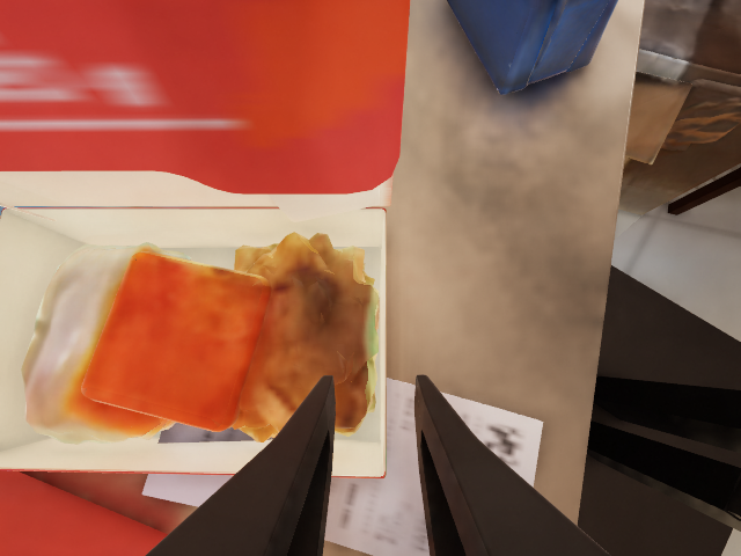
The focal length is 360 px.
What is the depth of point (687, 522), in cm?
69.1
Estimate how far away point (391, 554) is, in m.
0.168
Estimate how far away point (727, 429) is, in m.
0.443
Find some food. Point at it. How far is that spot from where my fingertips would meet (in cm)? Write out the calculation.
Where the fingertips would meet: at (374, 390), depth ≈ 10.8 cm
Food: at (181, 327), depth ≈ 14.7 cm
Forward = object depth - fingertip depth = 14.7 - 10.8 = 3.9 cm
Right of the fingertips ≈ -7.8 cm
Down from the fingertips ≈ -1.4 cm
Straight-line distance = √(forward² + right² + down²) = √(3.9² + (-7.8)² + (-1.4)²) = 8.8 cm
